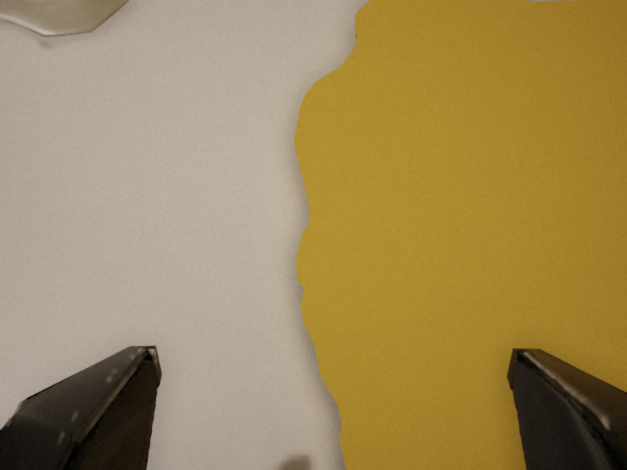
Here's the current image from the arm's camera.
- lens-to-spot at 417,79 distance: 15.1cm.
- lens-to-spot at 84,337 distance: 12.7cm.
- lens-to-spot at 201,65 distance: 16.0cm.
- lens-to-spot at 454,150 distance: 14.2cm.
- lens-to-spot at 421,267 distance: 12.9cm.
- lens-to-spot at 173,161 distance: 14.7cm.
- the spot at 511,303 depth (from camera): 12.5cm.
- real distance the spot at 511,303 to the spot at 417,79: 5.4cm.
